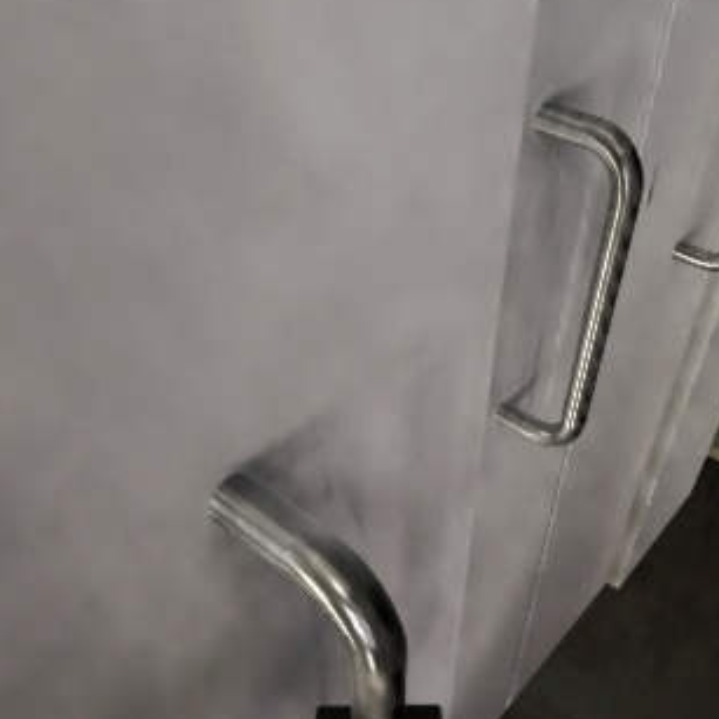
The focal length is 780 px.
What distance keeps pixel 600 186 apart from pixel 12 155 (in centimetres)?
22.2

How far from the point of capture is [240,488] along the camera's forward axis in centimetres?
10.4

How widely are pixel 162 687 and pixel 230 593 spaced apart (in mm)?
17

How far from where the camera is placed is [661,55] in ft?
0.848

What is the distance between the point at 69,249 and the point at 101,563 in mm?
40

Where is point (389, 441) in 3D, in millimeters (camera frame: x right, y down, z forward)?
(5, 15, 137)

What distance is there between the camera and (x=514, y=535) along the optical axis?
349 mm

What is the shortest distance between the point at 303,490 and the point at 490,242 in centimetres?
5.2

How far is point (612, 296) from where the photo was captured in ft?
0.713

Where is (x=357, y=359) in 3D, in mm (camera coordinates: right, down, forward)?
(0, 1, 118)

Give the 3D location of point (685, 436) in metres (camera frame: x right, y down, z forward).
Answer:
(0.224, 0.055, 0.527)

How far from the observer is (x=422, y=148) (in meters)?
0.110

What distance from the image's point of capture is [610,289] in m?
0.216

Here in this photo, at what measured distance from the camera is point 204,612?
115 mm

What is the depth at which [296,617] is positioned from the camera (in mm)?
137

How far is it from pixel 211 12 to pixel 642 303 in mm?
311

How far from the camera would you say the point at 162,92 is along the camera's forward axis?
3.01 inches
